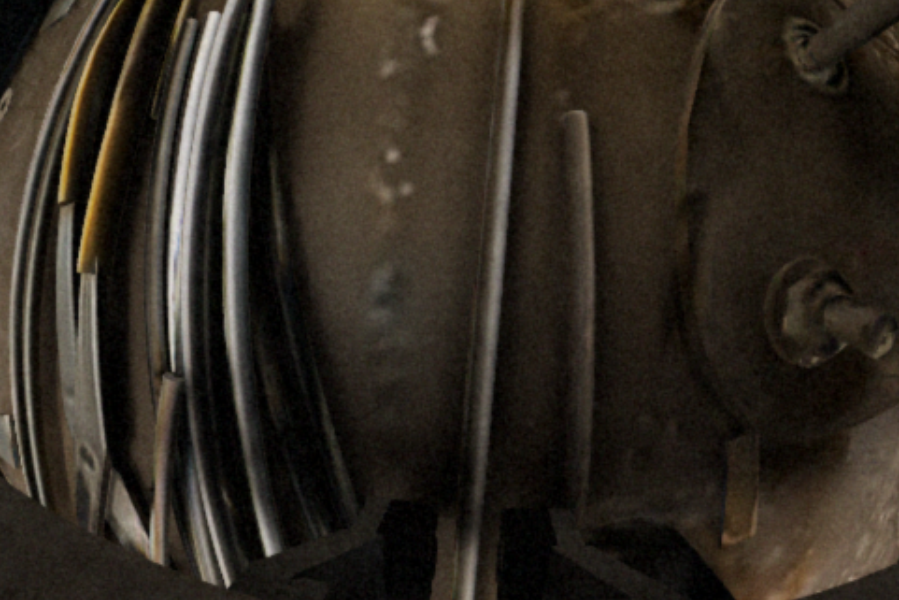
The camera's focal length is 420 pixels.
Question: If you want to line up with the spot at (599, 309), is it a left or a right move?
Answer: right

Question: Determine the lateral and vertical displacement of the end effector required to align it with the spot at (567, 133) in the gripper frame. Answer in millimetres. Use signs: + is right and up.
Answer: 22, 88

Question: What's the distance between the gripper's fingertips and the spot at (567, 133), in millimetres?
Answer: 91

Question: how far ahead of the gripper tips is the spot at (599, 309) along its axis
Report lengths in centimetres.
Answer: 1.2

